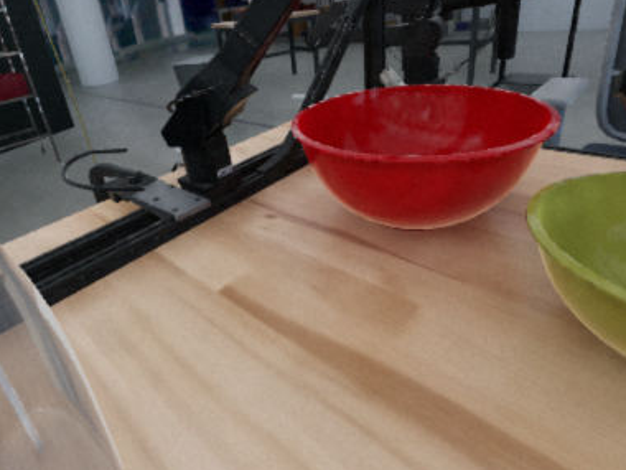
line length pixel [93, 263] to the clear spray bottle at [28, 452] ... 257 mm
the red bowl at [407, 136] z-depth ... 541 mm
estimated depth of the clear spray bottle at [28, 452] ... 164 mm
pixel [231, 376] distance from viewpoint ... 299 mm
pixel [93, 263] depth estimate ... 388 mm
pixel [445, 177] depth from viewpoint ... 337 mm
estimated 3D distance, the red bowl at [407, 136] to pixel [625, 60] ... 1105 mm
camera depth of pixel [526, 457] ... 253 mm
